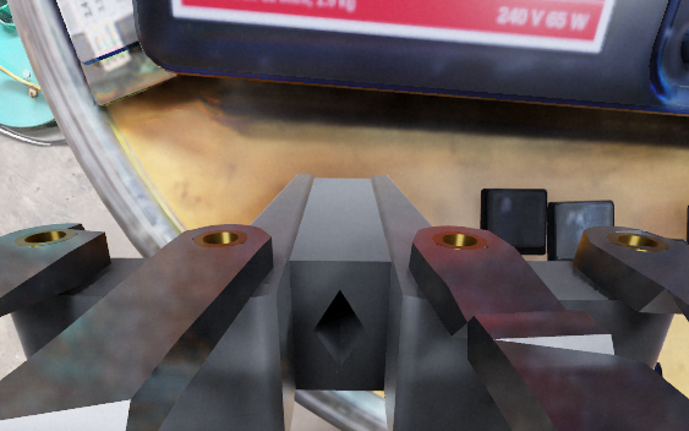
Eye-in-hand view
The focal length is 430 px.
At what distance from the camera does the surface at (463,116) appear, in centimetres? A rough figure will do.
Roughly 12 cm
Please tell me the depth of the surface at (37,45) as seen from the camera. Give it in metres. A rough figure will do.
Roughly 0.12 m
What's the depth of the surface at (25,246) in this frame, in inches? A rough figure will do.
Roughly 2 in
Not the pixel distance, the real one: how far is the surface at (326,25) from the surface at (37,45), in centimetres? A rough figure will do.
Roughly 8 cm
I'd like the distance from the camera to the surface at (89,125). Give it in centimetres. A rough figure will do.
Roughly 11 cm
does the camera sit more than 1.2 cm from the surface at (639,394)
Yep
